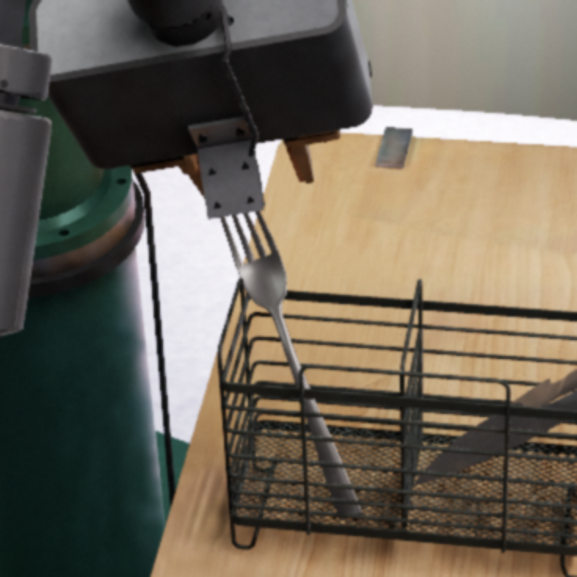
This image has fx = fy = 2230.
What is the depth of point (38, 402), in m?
1.428
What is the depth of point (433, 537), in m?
1.207
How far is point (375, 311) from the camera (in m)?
1.408
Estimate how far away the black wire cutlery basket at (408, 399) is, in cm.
121.3
